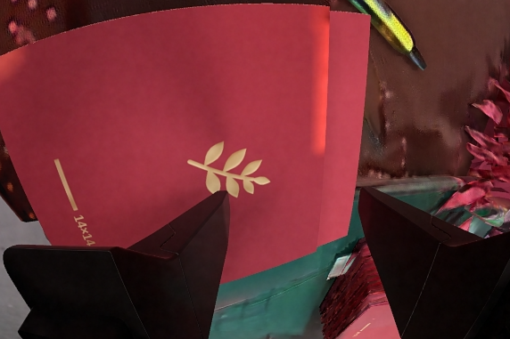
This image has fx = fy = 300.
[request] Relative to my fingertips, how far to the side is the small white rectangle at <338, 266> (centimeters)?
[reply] 7.0 cm right
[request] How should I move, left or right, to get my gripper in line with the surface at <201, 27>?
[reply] left
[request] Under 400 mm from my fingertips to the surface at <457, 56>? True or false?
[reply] true
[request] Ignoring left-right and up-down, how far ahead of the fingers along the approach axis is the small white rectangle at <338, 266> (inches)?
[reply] 5.6 in
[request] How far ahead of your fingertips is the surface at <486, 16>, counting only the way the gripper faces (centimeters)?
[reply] 14.5 cm
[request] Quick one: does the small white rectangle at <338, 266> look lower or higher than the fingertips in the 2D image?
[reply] lower
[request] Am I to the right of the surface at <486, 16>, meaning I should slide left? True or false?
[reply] false
